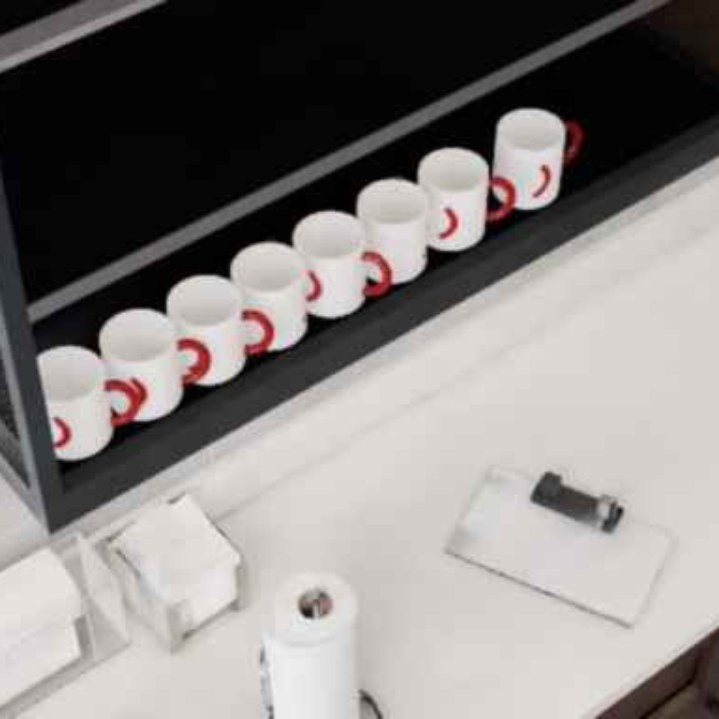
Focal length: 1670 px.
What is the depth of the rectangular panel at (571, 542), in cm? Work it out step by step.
Physical size ≈ 29.7 cm
Edges: (471, 500), (654, 577)
Size in pixels = √((654 − 471)² + (577 − 500)²) = 199 px
Distance = focal length × physical size ÷ size in pixels = 1670 × 29.7 ÷ 199 = 249.2 cm
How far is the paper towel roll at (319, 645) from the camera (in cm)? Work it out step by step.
Physical size ≈ 12.0 cm
Edges: (266, 645), (359, 645)
Size in pixels = 359 − 266 = 93 px
Distance = focal length × physical size ÷ size in pixels = 1670 × 12.0 ÷ 93 = 215.5 cm
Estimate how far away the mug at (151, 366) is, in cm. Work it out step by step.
Physical size ≈ 11.4 cm
Edges: (105, 324), (181, 393)
Size in pixels = √((181 − 105)² + (393 − 324)²) = 103 px
Distance = focal length × physical size ÷ size in pixels = 1670 × 11.4 ÷ 103 = 184.8 cm
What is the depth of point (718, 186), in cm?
290.8
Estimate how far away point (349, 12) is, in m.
1.862
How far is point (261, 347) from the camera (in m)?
1.852
